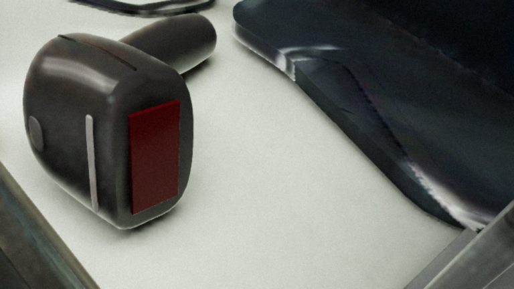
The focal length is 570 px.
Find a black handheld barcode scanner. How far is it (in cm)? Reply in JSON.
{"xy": [110, 142], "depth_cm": 19.3}
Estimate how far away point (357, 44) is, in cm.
32.0
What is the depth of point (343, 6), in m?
0.348
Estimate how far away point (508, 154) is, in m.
0.270
